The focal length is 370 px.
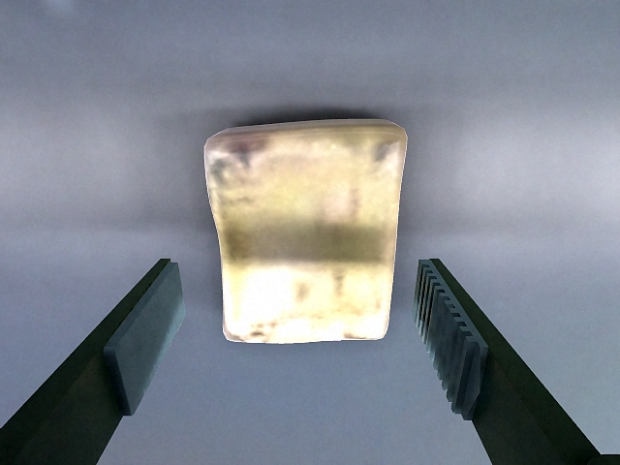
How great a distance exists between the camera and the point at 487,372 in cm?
8.8

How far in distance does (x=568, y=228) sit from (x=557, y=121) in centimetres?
5.1

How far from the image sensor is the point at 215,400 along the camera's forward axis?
214mm

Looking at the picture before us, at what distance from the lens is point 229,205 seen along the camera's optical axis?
0.139m

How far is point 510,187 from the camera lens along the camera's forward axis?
164 mm

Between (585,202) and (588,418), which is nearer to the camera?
(585,202)

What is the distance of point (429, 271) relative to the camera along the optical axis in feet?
0.403

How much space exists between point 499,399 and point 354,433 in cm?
16.6

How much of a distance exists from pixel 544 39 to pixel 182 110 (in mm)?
145

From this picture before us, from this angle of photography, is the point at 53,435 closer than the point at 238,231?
Yes

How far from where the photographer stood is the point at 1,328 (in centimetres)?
19.5

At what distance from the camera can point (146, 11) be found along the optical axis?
138 mm

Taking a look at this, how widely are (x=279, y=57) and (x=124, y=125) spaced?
0.071m

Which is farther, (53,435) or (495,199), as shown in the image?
(495,199)

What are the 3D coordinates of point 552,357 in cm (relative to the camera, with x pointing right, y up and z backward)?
(13.2, -6.8, -20.1)

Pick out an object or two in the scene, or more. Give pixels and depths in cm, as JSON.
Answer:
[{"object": "cream block", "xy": [321, 264], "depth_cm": 15.0}]

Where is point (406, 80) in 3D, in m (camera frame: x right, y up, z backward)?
(0.038, 0.061, -0.147)

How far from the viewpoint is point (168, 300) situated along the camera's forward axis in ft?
0.396
